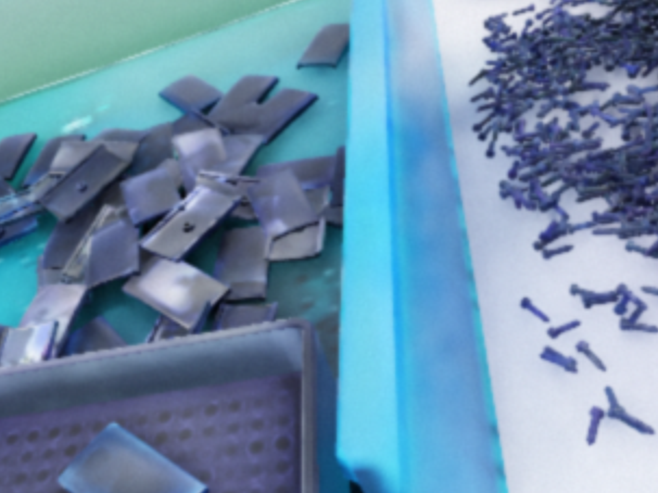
Please compute the straight-line distance between point (40, 392) and point (196, 1). In cm, please. Format: JSON
Answer:
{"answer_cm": 24.1}
Please compute the straight-line distance between point (457, 96) and the loose cover seen at (155, 487). In cm, please. Format: JSON
Answer:
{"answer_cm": 14.4}
Please compute the straight-line distance between point (33, 205) and point (470, 103). In cm, please. Format: JSON
Answer:
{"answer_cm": 14.1}
